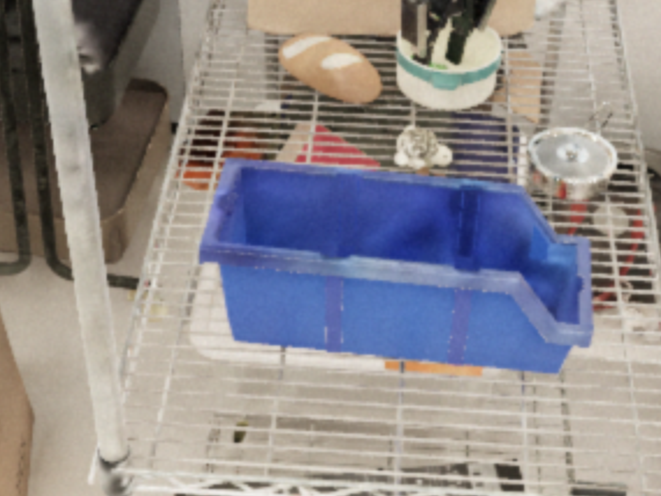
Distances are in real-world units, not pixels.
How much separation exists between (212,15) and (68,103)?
0.874 metres

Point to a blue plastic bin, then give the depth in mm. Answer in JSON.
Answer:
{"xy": [465, 302], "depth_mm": 1223}

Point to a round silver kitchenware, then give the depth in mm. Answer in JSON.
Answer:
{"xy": [562, 161], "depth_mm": 1493}

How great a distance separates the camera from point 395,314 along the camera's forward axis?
125.0 centimetres

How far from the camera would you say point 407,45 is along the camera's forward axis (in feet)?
5.454

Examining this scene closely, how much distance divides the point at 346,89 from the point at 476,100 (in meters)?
0.156

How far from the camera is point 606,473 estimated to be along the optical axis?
211.7 centimetres

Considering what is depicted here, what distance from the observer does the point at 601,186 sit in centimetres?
149.1

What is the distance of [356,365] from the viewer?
6.145 feet

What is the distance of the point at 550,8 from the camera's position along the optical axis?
1785 millimetres

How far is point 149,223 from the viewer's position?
8.414 feet

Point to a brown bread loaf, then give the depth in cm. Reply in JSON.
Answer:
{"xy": [328, 61], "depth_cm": 160.0}

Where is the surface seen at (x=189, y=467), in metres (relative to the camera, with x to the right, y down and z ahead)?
(-0.222, 0.344, 2.117)

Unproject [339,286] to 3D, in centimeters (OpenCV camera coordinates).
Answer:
(0.8, 3.5, 122.8)

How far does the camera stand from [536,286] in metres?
1.347
